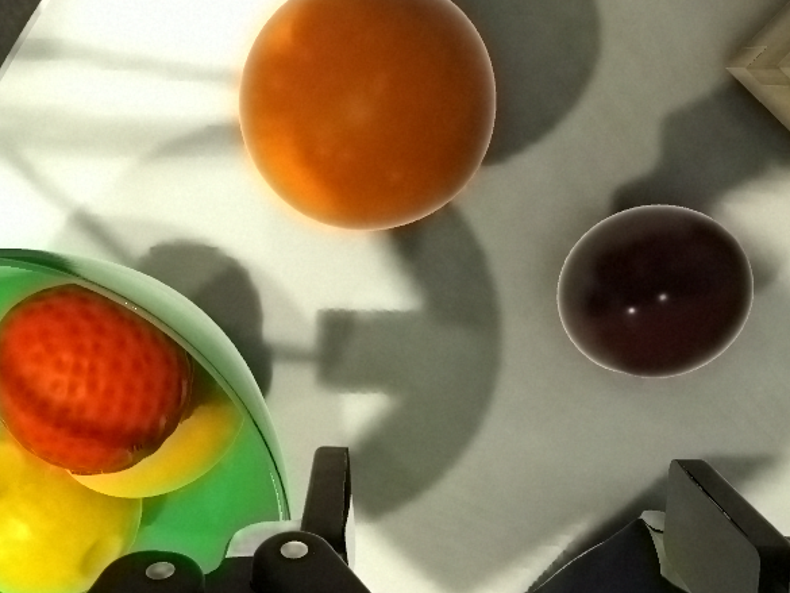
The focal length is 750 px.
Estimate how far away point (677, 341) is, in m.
0.21
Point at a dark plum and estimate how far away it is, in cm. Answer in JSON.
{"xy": [635, 296], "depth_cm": 21.2}
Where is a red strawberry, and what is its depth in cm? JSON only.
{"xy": [138, 381], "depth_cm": 17.6}
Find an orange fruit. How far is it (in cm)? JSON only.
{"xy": [417, 87], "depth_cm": 18.0}
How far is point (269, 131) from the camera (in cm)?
19.1
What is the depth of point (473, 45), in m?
0.19
